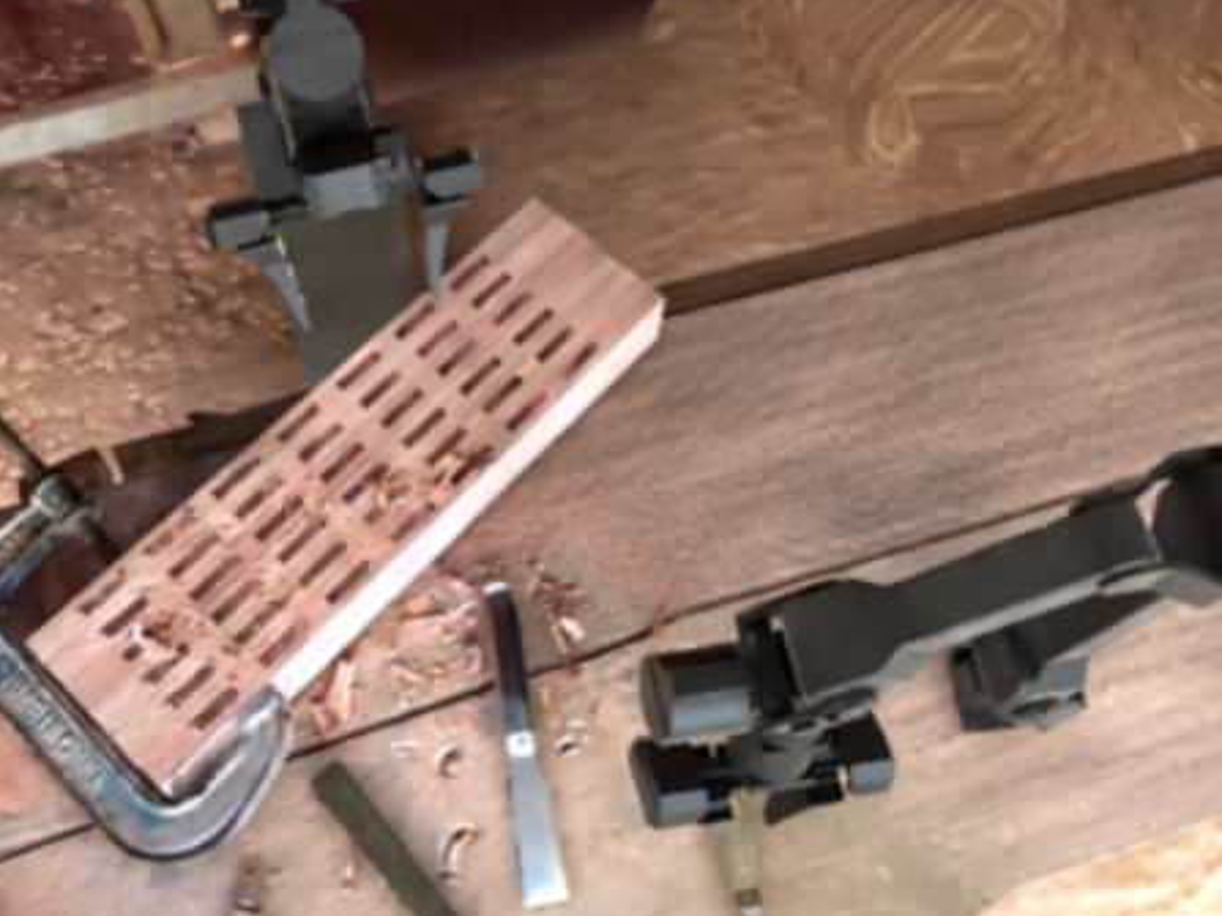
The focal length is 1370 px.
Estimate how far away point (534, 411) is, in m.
1.173
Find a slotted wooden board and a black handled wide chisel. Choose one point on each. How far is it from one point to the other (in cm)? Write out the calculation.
Slotted wooden board: at (143, 630), depth ≈ 102.5 cm
Black handled wide chisel: at (507, 665), depth ≈ 108.8 cm
Offset across the image ≈ 27.4 cm
Depth offset = 108.8 − 102.5 = 6.3 cm
Straight-line distance = √(offset across the image² + depth offset²) = √(27.4² + 6.3²) = 28.1 cm
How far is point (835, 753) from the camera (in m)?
0.982
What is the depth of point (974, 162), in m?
2.232
